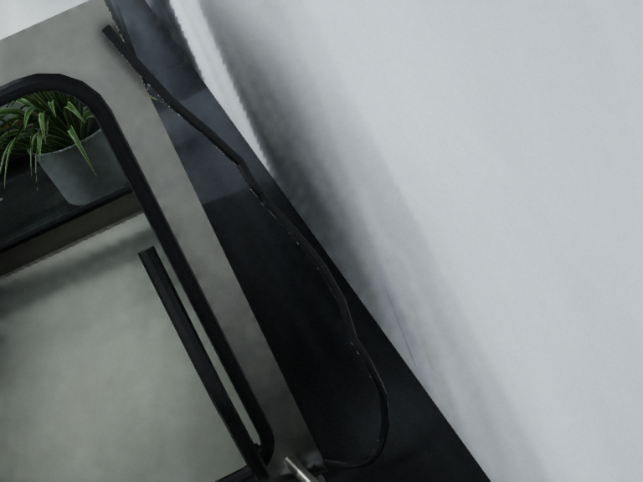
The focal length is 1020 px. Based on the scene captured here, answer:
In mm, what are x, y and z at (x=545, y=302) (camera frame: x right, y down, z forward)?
(116, 32, 528)

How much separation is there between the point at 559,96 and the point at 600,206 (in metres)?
0.047

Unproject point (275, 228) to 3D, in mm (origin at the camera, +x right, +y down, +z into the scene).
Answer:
(-68, -19, 1500)

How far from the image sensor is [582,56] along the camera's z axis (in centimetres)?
35.2

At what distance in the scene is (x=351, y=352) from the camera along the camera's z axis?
1.197 m

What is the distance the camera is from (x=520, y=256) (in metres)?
0.532

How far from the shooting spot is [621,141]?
1.158 ft

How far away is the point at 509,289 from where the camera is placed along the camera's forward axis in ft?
1.914

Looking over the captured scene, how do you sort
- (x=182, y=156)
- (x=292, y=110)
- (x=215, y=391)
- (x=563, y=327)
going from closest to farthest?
(x=563, y=327), (x=215, y=391), (x=292, y=110), (x=182, y=156)

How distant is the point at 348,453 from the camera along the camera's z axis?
1.061 m

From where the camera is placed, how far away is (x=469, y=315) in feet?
2.353

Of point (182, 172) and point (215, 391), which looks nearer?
point (182, 172)

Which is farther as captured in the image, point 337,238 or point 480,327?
point 337,238

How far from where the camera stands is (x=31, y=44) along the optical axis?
2.439 feet

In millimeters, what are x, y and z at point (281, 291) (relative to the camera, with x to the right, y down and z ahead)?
(-53, 67, 1354)

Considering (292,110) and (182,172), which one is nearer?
(182,172)

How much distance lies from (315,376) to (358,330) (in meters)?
0.084

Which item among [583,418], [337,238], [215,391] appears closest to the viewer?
[583,418]

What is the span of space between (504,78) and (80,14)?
1.356 feet

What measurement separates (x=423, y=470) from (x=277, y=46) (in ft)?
1.436

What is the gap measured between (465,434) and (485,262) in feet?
1.350

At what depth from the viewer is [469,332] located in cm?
74.4

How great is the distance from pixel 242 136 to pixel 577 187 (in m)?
1.424
